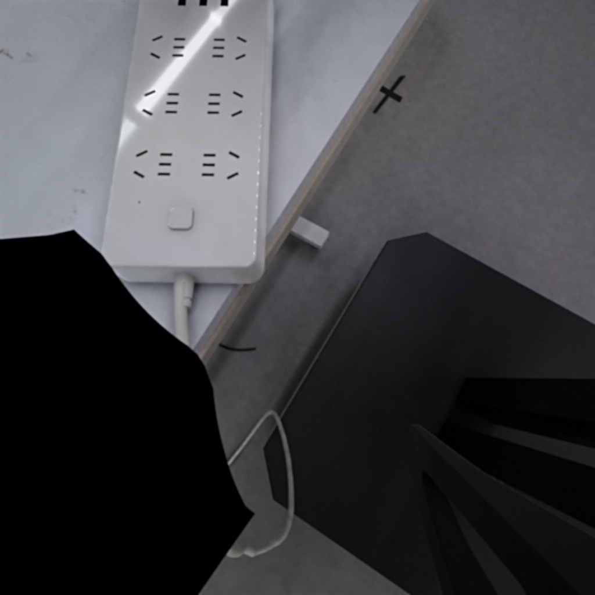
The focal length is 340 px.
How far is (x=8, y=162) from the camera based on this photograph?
22.4 cm

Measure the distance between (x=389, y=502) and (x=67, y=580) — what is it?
0.704m

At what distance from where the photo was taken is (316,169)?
24.1 cm

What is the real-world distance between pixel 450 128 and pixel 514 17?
526mm

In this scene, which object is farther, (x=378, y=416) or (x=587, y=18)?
(x=587, y=18)

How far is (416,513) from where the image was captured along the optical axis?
1.954 feet

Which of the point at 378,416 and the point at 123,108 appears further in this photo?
the point at 378,416

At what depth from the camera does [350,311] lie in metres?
0.678

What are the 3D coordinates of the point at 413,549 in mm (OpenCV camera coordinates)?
(201, 436, 583)

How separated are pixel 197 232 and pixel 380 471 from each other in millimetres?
590

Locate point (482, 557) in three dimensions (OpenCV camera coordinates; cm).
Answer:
(31.9, 44.8, 58.1)

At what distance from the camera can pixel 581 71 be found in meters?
1.121

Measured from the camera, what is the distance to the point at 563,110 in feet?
3.564

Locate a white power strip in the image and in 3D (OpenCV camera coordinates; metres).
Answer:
(203, 108), at (-0.056, -0.113, 0.202)

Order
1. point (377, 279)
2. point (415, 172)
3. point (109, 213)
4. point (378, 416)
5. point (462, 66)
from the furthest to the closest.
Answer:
point (462, 66) > point (415, 172) > point (377, 279) > point (378, 416) > point (109, 213)

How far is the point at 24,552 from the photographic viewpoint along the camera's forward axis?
0.62 inches

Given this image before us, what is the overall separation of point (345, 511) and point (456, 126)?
1117 millimetres

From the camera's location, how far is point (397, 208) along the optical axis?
1006mm
